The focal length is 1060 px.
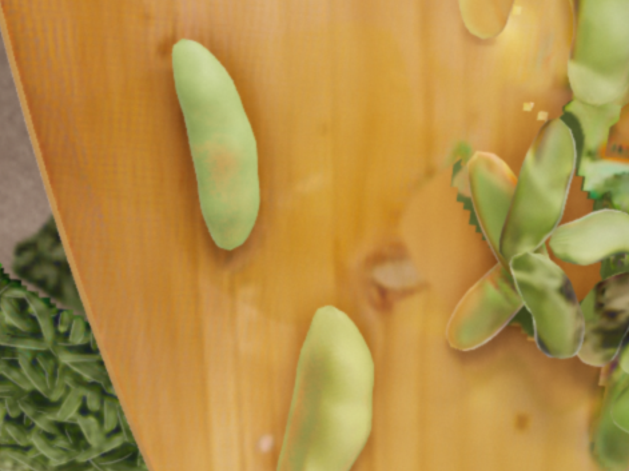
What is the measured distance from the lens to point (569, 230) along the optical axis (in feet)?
0.65

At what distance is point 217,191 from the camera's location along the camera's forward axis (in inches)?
8.40

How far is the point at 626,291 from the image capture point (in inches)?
8.10

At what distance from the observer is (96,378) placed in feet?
3.49

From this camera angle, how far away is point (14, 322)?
104.9 centimetres

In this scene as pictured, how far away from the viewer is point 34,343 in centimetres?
105.5

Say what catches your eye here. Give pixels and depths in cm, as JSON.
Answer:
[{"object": "green edamame pod", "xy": [317, 426], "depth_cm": 23.2}]

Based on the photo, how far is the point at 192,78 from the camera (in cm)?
20.5

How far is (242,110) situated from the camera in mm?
209
